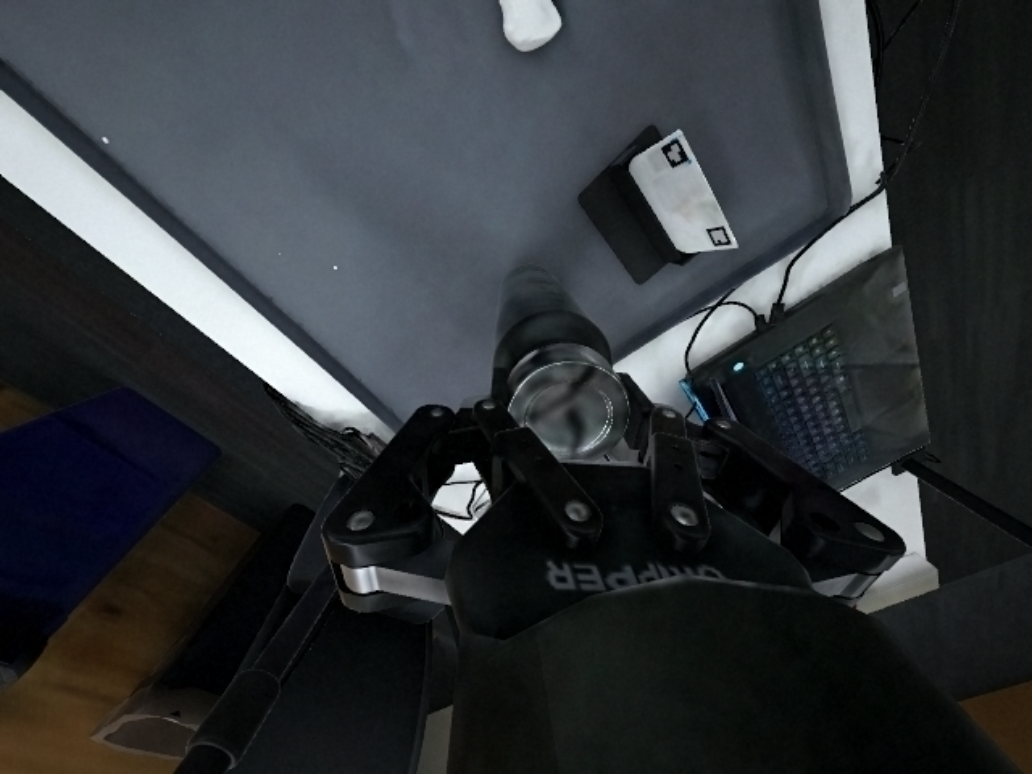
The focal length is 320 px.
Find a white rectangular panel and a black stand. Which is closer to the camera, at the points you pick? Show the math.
White rectangular panel: pixel (686, 210), depth ≈ 31.7 cm
Black stand: pixel (624, 200), depth ≈ 35.9 cm
Depths: 31.7 < 35.9
Closer to the camera: white rectangular panel
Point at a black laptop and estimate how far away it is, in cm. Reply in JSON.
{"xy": [813, 392], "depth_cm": 47.9}
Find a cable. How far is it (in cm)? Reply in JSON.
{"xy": [939, 58], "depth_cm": 30.6}
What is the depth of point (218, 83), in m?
0.296
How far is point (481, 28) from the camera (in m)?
0.291
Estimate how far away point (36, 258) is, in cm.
100.5
